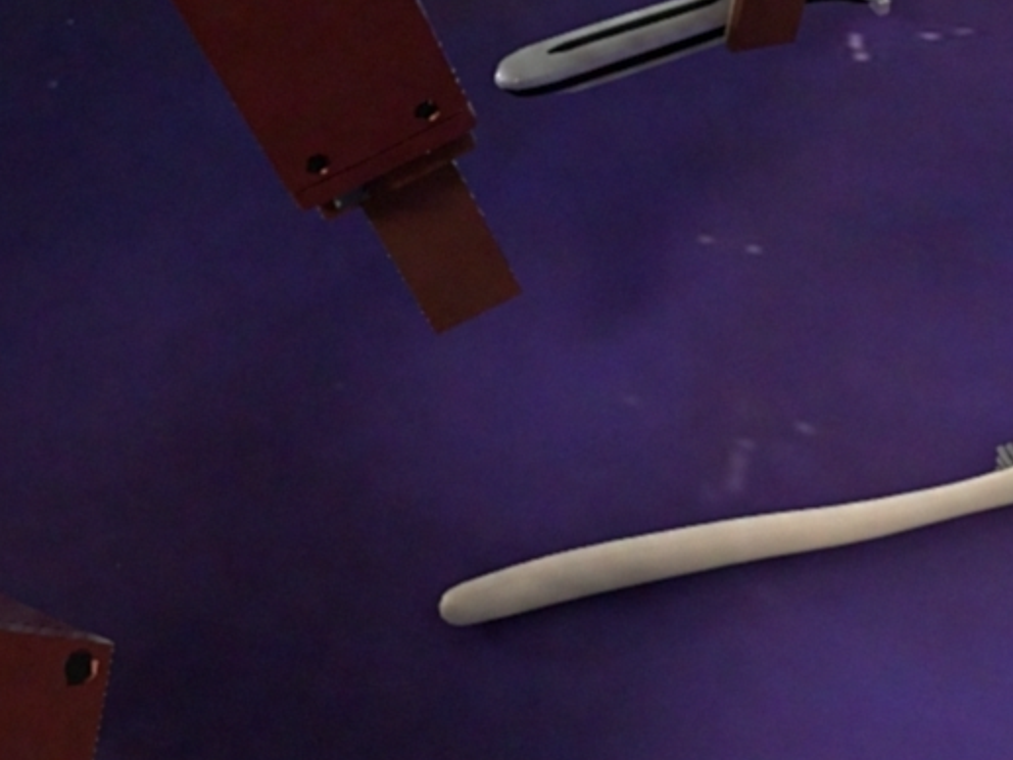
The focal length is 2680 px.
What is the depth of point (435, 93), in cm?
56.1
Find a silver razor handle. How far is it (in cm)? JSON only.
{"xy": [657, 36], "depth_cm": 79.9}
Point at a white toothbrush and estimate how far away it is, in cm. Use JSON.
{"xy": [626, 567], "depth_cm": 70.5}
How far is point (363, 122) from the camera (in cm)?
55.9
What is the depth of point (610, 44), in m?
0.794
